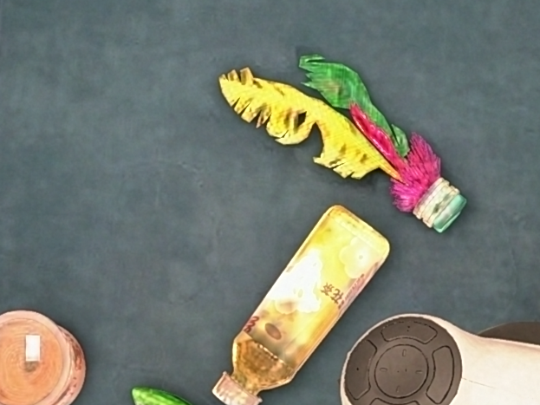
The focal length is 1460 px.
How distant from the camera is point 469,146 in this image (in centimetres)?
126.8

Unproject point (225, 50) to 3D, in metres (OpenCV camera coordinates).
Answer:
(-0.040, -0.136, 1.307)

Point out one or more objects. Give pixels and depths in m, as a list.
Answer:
- yellow drink bottle [290,299]: 1.210 m
- colourful feather shuttlecock [340,142]: 1.264 m

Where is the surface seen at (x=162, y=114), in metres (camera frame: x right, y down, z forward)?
(-0.096, -0.078, 1.306)

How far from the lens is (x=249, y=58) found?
1.303 metres

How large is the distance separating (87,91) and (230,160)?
5.73 inches

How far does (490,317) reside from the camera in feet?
4.085

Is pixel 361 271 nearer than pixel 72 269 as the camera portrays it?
Yes

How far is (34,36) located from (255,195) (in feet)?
0.829

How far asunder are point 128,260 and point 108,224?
1.48 inches

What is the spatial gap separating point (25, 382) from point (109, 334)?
88 millimetres

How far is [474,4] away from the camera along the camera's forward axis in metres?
1.285

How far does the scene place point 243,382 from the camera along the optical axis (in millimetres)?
1221

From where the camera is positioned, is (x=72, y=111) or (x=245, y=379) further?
(x=72, y=111)

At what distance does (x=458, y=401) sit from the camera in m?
0.809

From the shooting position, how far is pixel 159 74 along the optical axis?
1312 millimetres

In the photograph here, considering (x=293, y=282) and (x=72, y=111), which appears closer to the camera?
(x=293, y=282)

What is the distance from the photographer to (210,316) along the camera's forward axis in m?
1.275
